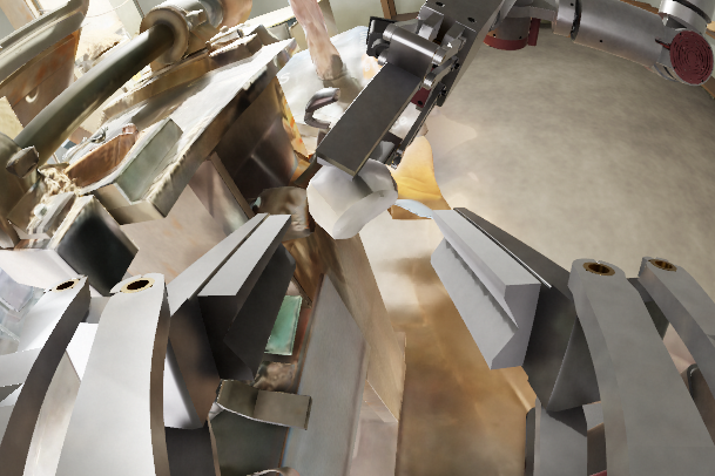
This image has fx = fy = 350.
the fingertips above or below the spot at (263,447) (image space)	above
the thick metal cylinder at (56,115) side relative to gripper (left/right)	left
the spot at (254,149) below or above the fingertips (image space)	above
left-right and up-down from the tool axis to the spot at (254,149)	left by 125 mm / up by 22 mm
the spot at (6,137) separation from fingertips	320 mm
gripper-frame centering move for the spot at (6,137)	left by 298 mm / up by 74 mm
